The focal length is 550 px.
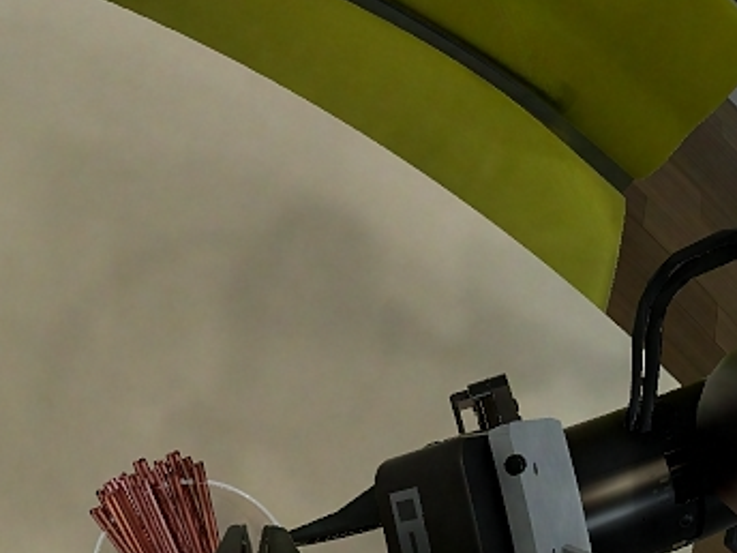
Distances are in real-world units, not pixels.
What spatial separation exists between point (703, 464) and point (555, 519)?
6.5 cm

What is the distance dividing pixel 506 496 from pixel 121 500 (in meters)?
0.160

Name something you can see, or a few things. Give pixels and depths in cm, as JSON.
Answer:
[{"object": "red straw", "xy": [95, 513], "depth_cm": 18.0}]

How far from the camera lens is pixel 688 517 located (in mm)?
148

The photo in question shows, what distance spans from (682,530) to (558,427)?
0.237ft

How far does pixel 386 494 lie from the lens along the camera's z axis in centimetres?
11.0

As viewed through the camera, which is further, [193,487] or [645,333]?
[193,487]

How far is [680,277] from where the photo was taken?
0.484 feet

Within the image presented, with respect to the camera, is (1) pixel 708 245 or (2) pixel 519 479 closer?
(2) pixel 519 479

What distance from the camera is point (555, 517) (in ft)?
0.369

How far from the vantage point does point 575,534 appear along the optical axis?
0.391ft

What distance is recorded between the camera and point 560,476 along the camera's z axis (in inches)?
4.88

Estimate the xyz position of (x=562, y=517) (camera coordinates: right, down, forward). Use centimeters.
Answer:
(4.8, 5.4, 11.6)

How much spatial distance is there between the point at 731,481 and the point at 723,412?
0.064ft

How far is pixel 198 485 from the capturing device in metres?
0.208

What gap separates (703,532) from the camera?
5.97 inches

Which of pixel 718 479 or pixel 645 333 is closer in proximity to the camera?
pixel 718 479

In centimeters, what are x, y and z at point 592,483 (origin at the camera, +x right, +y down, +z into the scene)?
(7.5, 6.2, 15.8)
